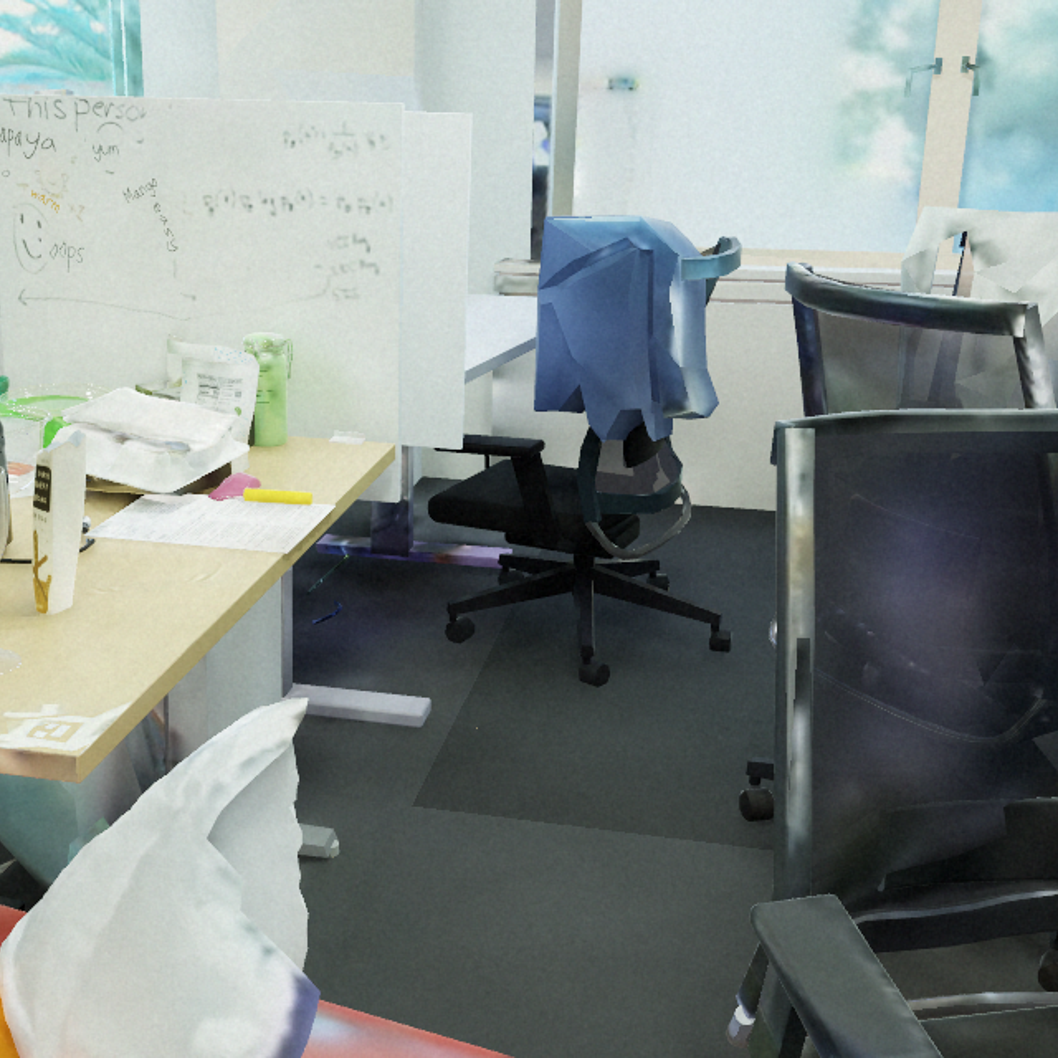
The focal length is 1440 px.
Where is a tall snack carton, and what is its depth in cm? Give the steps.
Location: (55, 594)
Edge pixels: (59, 441), (59, 611)
Apparent size = 611 - 441 = 170 px
Physical size: about 19.9 cm
Distance = focal length * physical size / apparent size = 1440 * 19.9 / 170 = 168.6 cm
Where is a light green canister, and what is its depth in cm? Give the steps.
Location: (276, 366)
Edge pixels: (266, 332), (266, 445)
Apparent size = 445 - 332 = 113 px
Physical size: about 18.2 cm
Distance = focal length * physical size / apparent size = 1440 * 18.2 / 113 = 231.9 cm
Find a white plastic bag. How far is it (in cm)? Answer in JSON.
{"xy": [157, 923], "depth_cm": 103.1}
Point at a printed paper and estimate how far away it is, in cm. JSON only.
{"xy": [187, 509], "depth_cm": 199.9}
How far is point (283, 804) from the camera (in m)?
1.085
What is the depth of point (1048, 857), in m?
1.531
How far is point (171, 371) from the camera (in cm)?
241.9
